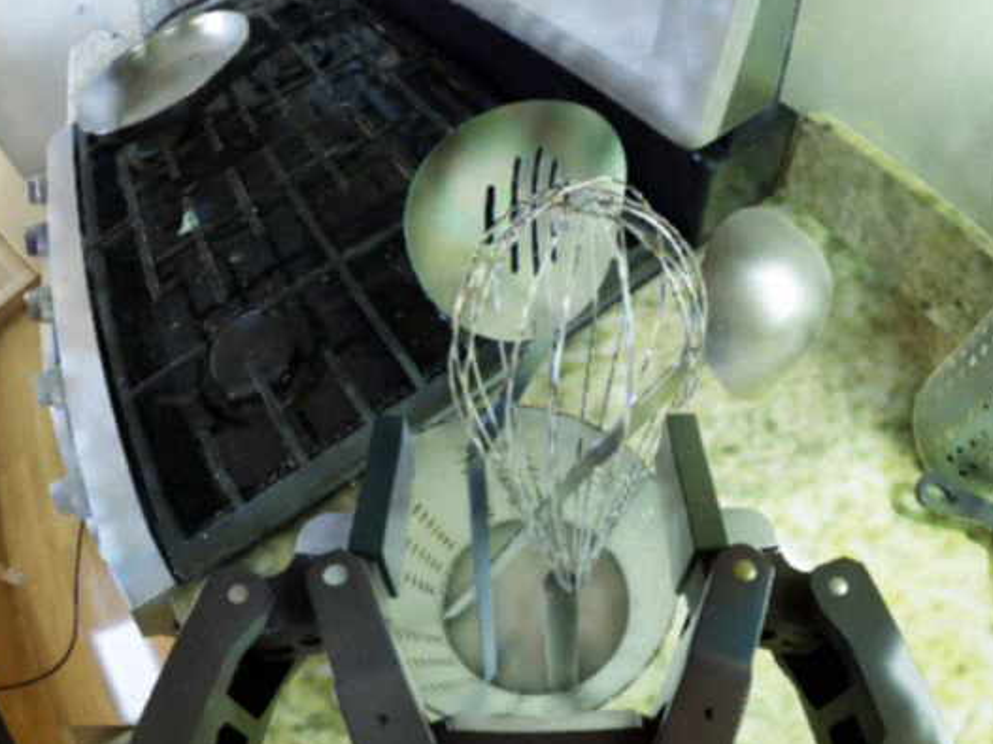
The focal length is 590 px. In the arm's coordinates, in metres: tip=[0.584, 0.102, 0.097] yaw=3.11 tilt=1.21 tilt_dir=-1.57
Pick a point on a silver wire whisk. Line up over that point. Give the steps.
Silver wire whisk: at (561, 635)
Going straight down, the gripper lands at: (548, 527)
Gap right in the picture ≈ 0.004 m
Gap up in the picture ≈ -0.046 m
Picture right, in the arm's axes = (cos(yaw), sin(yaw)) = (cos(3.11), sin(3.11)) = (-1.000, 0.032)
Picture up, in the arm's axes = (-sin(yaw), cos(yaw)) = (-0.032, -1.000)
Move = gap right * picture right + gap up * picture up = 0.004 * (-1.000, 0.032) + (-0.046) * (-0.032, -1.000) = (-0.003, 0.046) m
New position = tip + move = (0.584, 0.102) + (-0.003, 0.046) = (0.581, 0.148) m
Distance to move = sqrt((-0.003)^2 + 0.046^2) = 0.046 m
Lined up already (within 0.02 m)? 0.046 >= 0.02, so no
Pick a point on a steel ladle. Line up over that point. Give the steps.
Steel ladle: at (763, 303)
Going straight down, the gripper lands at: (548, 527)
Gap right in the picture ≈ 0.075 m
Gap up in the picture ≈ 0.048 m
Picture right, in the arm's axes = (cos(yaw), sin(yaw)) = (cos(3.11), sin(3.11)) = (-1.000, 0.032)
Picture up, in the arm's axes = (-sin(yaw), cos(yaw)) = (-0.032, -1.000)
Move = gap right * picture right + gap up * picture up = 0.075 * (-1.000, 0.032) + 0.048 * (-0.032, -1.000) = (-0.077, -0.046) m
New position = tip + move = (0.584, 0.102) + (-0.077, -0.046) = (0.507, 0.056) m
Distance to move = sqrt((-0.077)^2 + (-0.046)^2) = 0.090 m
Lined up already (within 0.02 m)? 0.090 >= 0.02, so no
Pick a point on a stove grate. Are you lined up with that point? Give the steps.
Stove grate: at (167, 527)
Going straight down, the gripper lands at: (548, 527)
Gap right in the picture ≈ -0.278 m
Gap up in the picture ≈ 0.006 m
Picture right, in the arm's axes = (cos(yaw), sin(yaw)) = (cos(3.11), sin(3.11)) = (-1.000, 0.032)
Picture up, in the arm's axes = (-sin(yaw), cos(yaw)) = (-0.032, -1.000)
Move = gap right * picture right + gap up * picture up = -0.278 * (-1.000, 0.032) + 0.006 * (-0.032, -1.000) = (0.278, -0.015) m
New position = tip + move = (0.584, 0.102) + (0.278, -0.015) = (0.862, 0.087) m
Distance to move = sqrt(0.278^2 + (-0.015)^2) = 0.278 m
Lined up (within 0.02 m)? 0.278 >= 0.02, so no
